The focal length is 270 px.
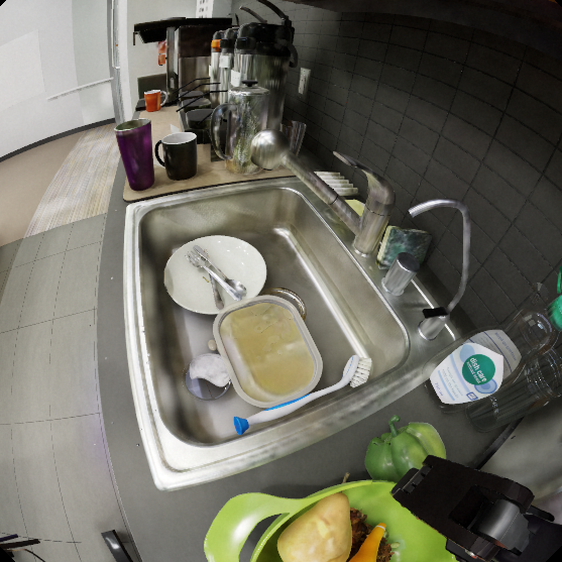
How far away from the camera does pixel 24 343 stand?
102.1cm

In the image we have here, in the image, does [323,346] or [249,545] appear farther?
[323,346]

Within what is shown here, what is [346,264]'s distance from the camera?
19.71 inches

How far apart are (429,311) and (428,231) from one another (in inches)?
8.62

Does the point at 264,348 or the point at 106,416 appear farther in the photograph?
the point at 264,348

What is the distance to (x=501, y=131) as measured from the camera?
0.871 ft

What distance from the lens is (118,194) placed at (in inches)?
21.52

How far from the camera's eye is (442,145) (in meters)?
0.381

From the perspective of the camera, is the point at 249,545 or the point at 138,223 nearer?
the point at 249,545

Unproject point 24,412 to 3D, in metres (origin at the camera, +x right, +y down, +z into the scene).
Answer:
(-1.293, 0.672, 0.794)

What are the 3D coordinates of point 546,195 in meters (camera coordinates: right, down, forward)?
(0.377, -0.119, 0.233)

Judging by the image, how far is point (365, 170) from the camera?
12.79 inches

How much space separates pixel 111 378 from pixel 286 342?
0.935 ft

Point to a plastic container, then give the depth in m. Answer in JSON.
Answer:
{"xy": [281, 344], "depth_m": 0.450}

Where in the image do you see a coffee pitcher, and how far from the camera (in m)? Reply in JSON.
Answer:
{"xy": [242, 115], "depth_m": 0.510}

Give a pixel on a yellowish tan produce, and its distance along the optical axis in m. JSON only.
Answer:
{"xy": [305, 555], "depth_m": 0.138}

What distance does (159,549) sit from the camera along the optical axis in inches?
6.39

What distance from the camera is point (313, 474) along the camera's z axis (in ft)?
0.810

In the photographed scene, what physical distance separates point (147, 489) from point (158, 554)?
0.268 ft

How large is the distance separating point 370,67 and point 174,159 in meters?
0.504

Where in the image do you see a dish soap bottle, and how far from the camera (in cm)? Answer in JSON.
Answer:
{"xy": [475, 364], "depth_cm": 23.5}
